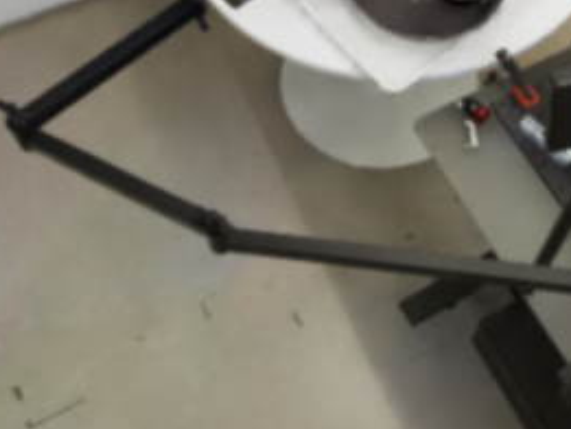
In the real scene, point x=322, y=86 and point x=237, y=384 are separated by 2.7 ft, point to point.
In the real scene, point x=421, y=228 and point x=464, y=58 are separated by 2.4 ft, point to point.
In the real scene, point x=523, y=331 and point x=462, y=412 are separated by 1.0 ft, point to point.
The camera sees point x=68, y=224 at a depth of 7.6 ft.
